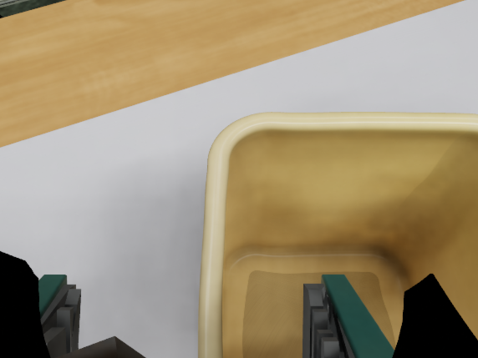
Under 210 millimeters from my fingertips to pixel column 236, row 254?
yes
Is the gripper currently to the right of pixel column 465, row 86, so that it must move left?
no
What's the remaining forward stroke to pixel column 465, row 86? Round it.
roughly 18 centimeters
